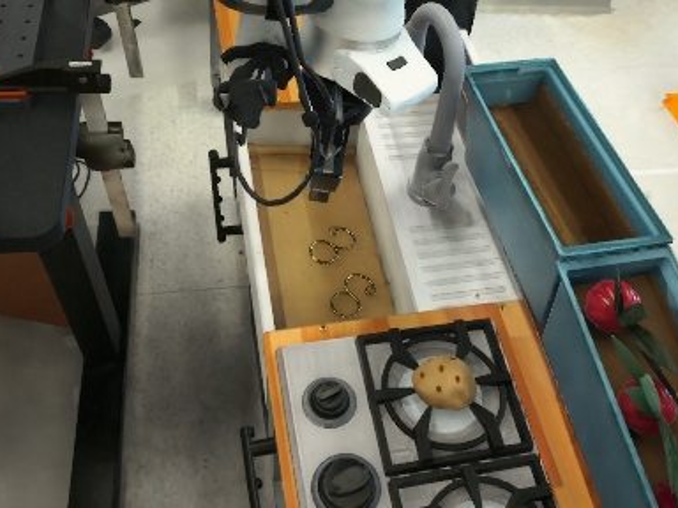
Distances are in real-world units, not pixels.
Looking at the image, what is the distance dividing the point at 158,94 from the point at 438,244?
1145 mm

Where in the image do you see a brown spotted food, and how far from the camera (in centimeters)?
(458,388), 64.3 centimeters

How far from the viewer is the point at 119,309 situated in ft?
4.45

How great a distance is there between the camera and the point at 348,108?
0.65 metres

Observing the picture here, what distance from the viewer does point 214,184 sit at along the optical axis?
1.11 metres

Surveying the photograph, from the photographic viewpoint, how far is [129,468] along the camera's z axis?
4.011ft

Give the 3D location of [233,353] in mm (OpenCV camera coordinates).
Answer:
(-194, 185, 1360)

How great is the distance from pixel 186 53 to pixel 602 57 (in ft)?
3.67

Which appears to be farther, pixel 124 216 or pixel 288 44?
pixel 124 216

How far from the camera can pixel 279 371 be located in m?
0.70

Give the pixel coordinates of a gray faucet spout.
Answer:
(431, 13)

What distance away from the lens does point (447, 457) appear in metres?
0.64

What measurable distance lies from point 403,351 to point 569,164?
24.9cm

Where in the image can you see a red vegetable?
(650,397)

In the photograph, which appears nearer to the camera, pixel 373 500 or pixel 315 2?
pixel 315 2

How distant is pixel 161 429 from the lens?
1265 millimetres

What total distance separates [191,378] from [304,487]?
0.74 meters

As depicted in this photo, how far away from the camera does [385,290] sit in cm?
89.0

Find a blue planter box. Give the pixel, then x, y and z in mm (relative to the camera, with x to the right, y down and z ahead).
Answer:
(500, 196), at (160, -57, 717)

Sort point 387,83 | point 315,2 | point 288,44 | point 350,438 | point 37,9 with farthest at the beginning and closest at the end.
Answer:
point 37,9 > point 350,438 > point 387,83 > point 315,2 > point 288,44

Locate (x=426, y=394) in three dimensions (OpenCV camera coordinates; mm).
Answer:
(78, 125, 648)
